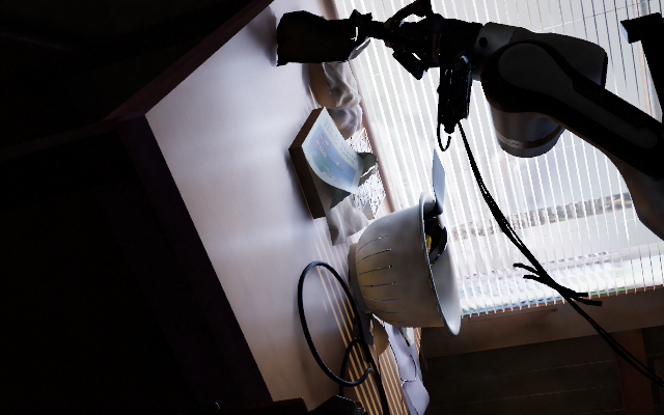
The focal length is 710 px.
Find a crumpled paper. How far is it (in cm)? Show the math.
Pixel: (293, 30)
Endpoints: (277, 38), (373, 35)
Apparent size = sqrt((373 - 277)^2 + (38 - 35)^2) = 96 px
Actual size: about 15.8 cm
Distance = focal length * actual size / apparent size = 710 * 15.8 / 96 = 116.9 cm
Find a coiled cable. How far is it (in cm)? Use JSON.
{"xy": [383, 399], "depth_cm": 125.9}
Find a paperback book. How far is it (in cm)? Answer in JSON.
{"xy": [323, 142], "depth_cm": 117.4}
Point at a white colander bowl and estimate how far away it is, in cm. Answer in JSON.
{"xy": [423, 293], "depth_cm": 117.6}
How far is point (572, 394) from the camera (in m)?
1.937
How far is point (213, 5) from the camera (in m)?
1.495
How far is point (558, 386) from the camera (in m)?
1.931
